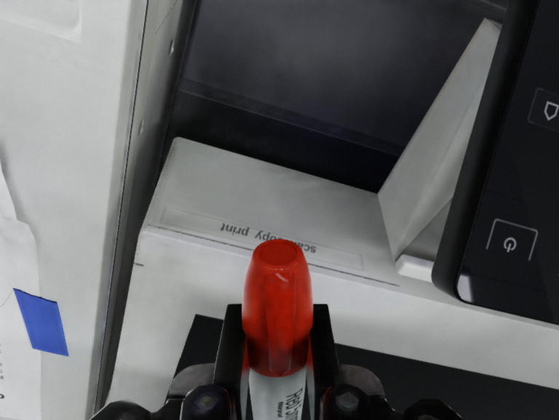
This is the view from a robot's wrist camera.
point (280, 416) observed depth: 17 centimeters.
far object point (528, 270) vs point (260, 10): Point (260, 10).
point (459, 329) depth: 26 centimeters.
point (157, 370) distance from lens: 29 centimeters.
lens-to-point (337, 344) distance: 27 centimeters.
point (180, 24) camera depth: 34 centimeters.
